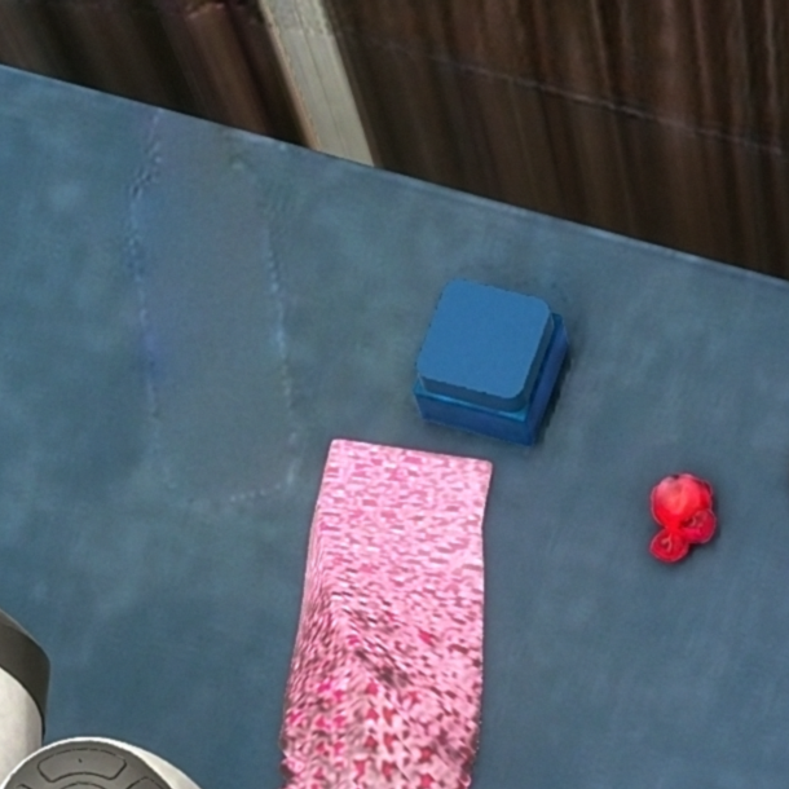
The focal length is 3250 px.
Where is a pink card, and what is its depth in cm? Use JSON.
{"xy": [355, 453], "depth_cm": 168.8}
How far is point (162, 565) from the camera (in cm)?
168.0
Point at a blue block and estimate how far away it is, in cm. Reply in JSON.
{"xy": [492, 377], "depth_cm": 163.9}
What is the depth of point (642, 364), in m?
1.690
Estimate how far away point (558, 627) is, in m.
1.635
